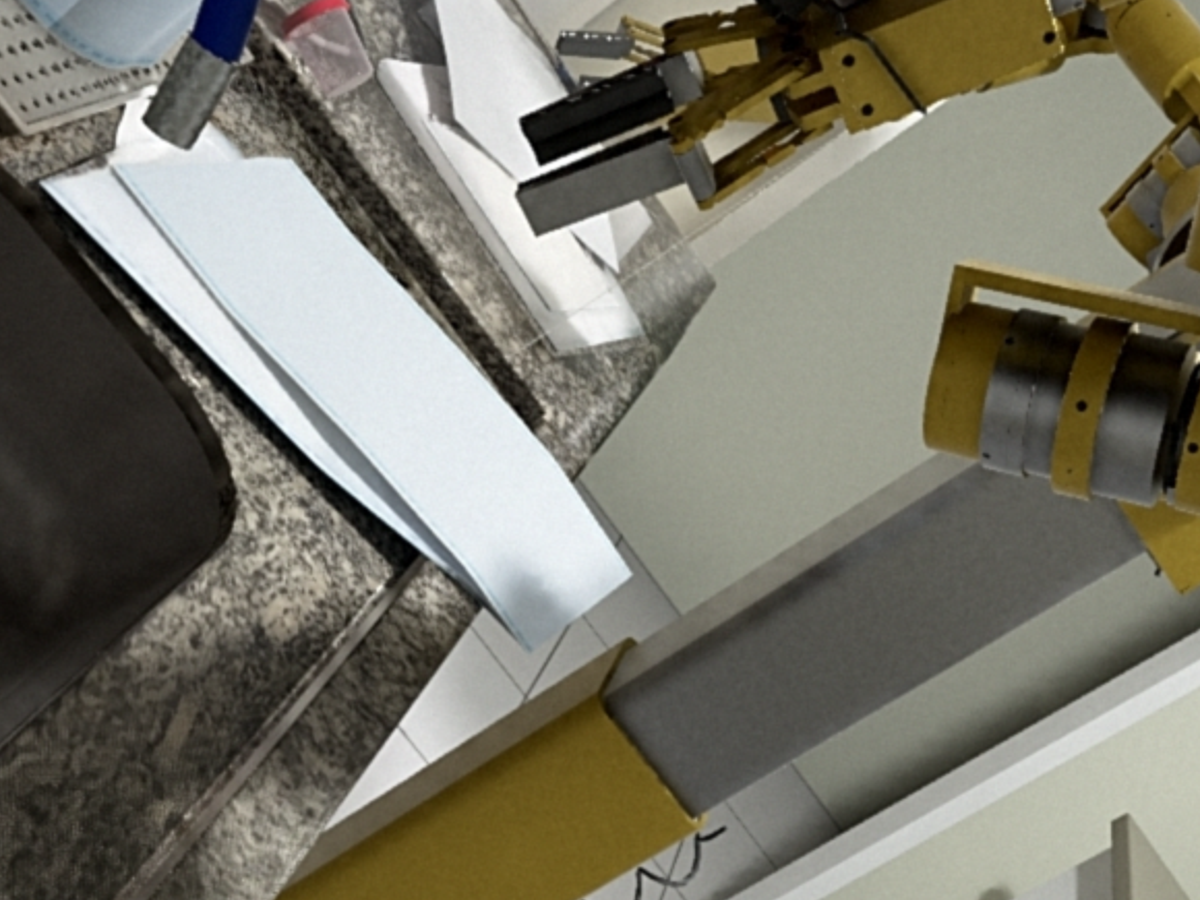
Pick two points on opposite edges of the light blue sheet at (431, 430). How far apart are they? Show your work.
Real size ≈ 38.9 cm
Edges: (198, 163), (587, 609)
Apparent size = √((587 - 198)² + (609 - 163)²) = 592 px
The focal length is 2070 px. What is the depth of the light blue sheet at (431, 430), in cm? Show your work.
Distance = focal length · real size / apparent size = 2070 · 38.9 / 592 = 136.0 cm
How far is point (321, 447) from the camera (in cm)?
127.9
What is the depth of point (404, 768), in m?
3.018
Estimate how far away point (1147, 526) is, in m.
1.614
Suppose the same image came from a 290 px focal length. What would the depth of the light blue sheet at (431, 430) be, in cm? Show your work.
Distance = focal length · real size / apparent size = 290 · 38.9 / 592 = 19.1 cm
